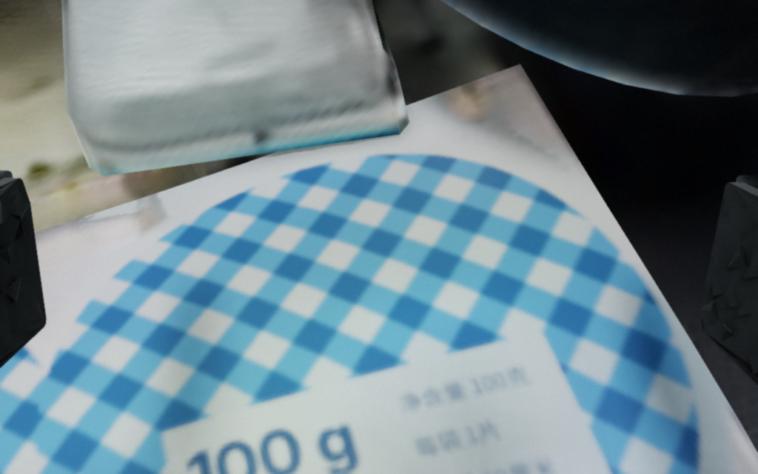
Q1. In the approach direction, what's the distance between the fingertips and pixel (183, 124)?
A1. 8.4cm.

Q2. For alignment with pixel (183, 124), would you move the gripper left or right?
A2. Left.

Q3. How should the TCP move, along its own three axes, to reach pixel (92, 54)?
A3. Left 7.5cm, up 2.2cm, forward 9.2cm.

